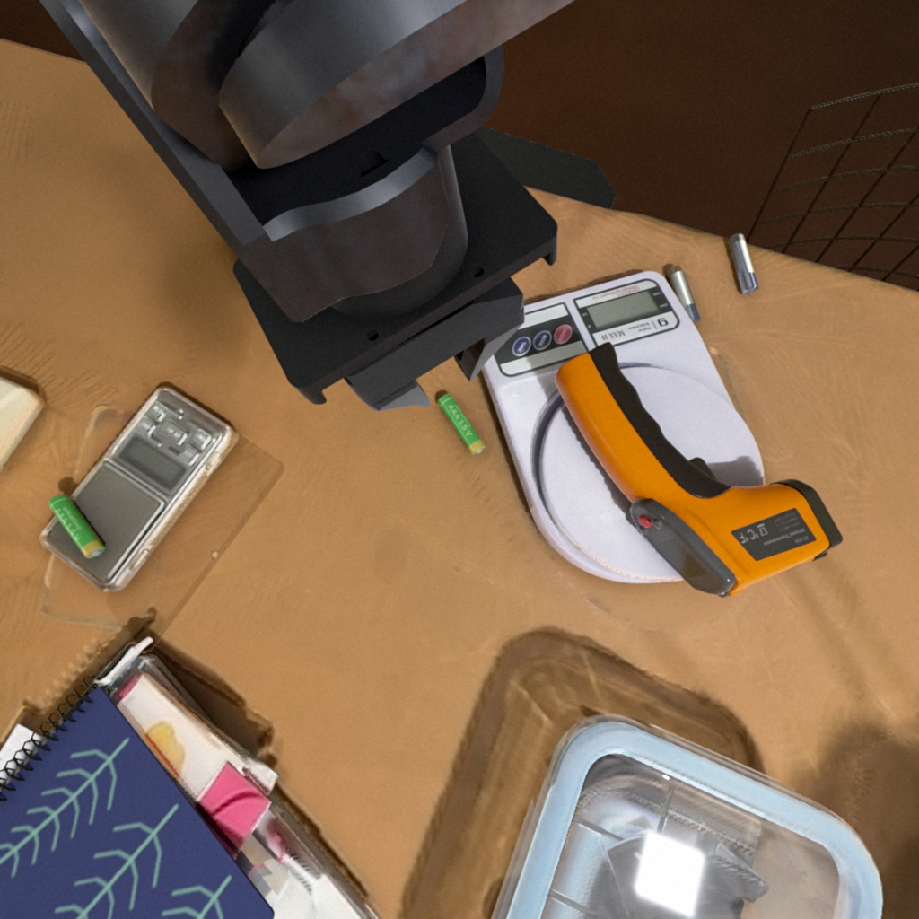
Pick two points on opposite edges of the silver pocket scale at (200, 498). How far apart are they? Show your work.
Actual size ≈ 12.2 cm
Edge pixels: (98, 588), (222, 421)
Size in pixels = √((222 - 98)² + (588 - 421)²) = 208 px
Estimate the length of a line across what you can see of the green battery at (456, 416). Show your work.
Actual size ≈ 4.5 cm
Edge pixels: (442, 395), (480, 452)
Size in pixels = √((480 - 442)² + (452 - 395)²) = 69 px
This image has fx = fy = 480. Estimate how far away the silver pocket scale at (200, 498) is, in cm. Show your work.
Depth = focal length × actual size / size in pixels = 480 × 12.2 / 208 = 28.2 cm
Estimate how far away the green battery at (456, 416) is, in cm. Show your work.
Depth = focal length × actual size / size in pixels = 480 × 4.5 / 69 = 31.3 cm
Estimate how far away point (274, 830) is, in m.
0.258
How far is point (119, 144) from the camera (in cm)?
38.8
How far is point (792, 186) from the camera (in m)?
0.395
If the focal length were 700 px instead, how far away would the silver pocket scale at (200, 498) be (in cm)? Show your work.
Depth = focal length × actual size / size in pixels = 700 × 12.2 / 208 = 41.1 cm
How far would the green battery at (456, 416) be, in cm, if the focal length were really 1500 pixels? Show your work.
Depth = focal length × actual size / size in pixels = 1500 × 4.5 / 69 = 97.8 cm
